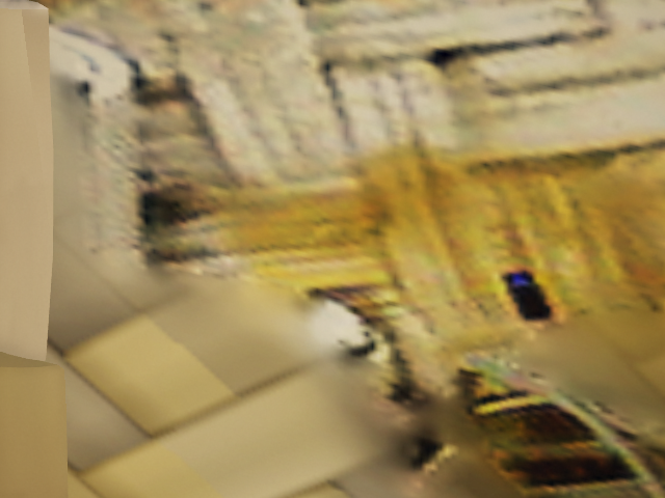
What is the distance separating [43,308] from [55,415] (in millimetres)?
35

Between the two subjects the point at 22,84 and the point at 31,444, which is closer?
the point at 22,84

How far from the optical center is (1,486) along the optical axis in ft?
1.732

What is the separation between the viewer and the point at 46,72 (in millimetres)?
433

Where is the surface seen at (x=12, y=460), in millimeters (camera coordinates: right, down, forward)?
(-75, 49, 519)

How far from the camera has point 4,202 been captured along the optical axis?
0.461 metres

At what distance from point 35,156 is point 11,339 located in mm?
60

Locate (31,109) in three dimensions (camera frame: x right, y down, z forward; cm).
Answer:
(-6.0, -2.8, 44.0)

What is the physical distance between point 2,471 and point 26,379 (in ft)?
0.119

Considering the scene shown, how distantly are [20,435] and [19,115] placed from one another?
10.0cm

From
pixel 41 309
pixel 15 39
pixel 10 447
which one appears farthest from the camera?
pixel 10 447

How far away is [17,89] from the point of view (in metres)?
0.436

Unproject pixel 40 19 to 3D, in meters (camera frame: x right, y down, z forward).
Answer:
(-0.056, -0.044, 0.423)

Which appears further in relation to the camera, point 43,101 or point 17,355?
point 17,355

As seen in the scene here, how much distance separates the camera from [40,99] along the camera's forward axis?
438 mm

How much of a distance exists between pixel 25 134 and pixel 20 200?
20 mm

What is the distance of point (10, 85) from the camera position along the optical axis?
1.430 ft

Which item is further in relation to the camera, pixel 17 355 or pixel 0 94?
pixel 17 355

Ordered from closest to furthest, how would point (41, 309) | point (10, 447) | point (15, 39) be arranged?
point (15, 39) → point (41, 309) → point (10, 447)

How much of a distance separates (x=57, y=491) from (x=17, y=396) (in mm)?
36

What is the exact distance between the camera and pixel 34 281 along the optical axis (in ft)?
1.566

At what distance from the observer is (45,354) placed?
49.5 centimetres

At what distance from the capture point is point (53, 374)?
49.7cm
